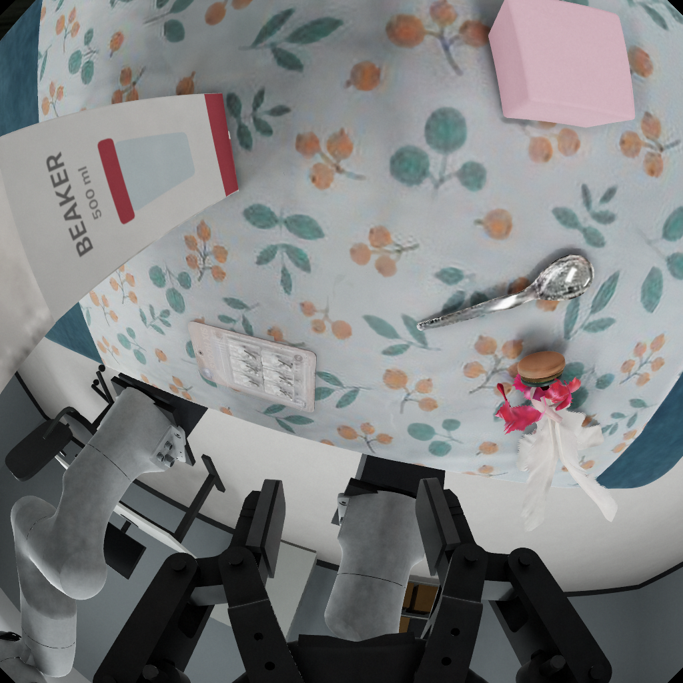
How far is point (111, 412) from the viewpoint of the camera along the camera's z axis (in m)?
0.497

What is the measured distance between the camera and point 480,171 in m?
0.201

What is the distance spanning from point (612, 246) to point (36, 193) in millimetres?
375

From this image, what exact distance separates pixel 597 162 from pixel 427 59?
0.475 ft

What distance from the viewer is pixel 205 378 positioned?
0.439m

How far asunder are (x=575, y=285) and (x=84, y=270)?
0.340m

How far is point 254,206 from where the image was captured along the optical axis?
0.266 meters

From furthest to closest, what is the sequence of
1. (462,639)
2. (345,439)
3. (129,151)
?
(345,439) > (129,151) > (462,639)

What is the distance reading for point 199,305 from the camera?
14.06 inches

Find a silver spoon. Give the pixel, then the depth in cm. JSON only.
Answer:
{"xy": [569, 273], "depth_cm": 21.8}

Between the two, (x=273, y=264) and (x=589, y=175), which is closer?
(x=589, y=175)

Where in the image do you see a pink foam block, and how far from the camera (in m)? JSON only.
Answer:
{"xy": [558, 43], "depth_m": 0.089}

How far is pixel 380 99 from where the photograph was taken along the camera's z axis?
0.619ft

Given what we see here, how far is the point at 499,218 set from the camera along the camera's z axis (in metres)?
0.216

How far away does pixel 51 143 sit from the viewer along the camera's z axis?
89 millimetres

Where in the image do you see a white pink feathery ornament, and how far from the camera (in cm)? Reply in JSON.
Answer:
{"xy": [546, 408], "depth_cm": 24.9}

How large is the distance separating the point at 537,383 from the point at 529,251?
0.112m

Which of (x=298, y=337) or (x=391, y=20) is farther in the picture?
(x=298, y=337)

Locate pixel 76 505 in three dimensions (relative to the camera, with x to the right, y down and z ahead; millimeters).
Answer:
(-414, 256, 343)

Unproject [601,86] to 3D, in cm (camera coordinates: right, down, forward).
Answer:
(13.9, -13.6, 9.4)
